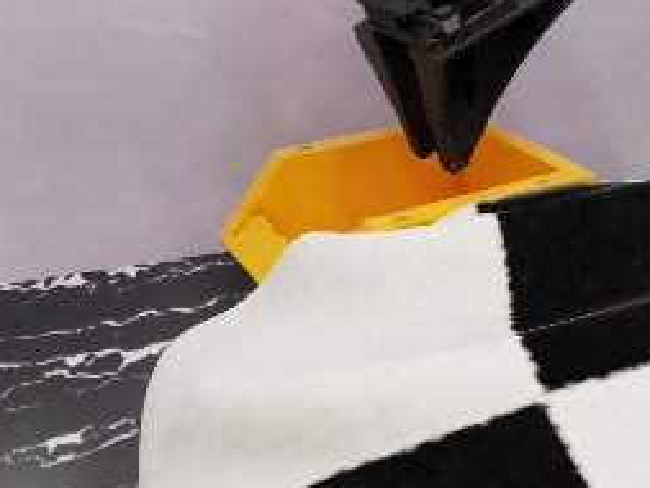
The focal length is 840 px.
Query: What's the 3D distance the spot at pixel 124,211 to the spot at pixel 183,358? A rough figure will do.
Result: 0.31 meters
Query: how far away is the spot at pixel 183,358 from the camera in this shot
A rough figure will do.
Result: 0.31 meters
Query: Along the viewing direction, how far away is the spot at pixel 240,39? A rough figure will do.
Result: 0.56 meters
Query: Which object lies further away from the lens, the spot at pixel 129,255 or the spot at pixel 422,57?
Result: the spot at pixel 129,255
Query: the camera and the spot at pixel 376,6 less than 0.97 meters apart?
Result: yes
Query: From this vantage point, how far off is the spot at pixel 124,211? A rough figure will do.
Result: 0.60 meters
